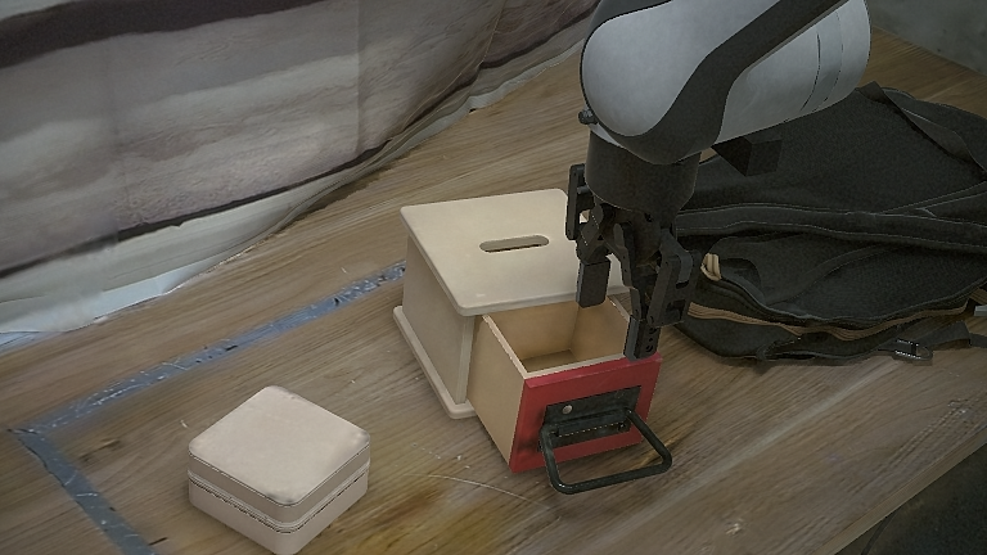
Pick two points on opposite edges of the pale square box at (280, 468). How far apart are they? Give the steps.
Physical size ≈ 11.6 cm
Endpoints: (209, 427), (348, 508)
Size in pixels = √((348 − 209)² + (508 − 427)²) = 161 px
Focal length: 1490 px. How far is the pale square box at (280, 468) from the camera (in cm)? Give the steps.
Depth = focal length × physical size / size in pixels = 1490 × 11.6 / 161 = 107.4 cm
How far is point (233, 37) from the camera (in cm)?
127.9
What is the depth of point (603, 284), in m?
1.096
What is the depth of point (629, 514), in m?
1.123
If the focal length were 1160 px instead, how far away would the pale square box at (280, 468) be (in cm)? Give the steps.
Depth = focal length × physical size / size in pixels = 1160 × 11.6 / 161 = 83.6 cm
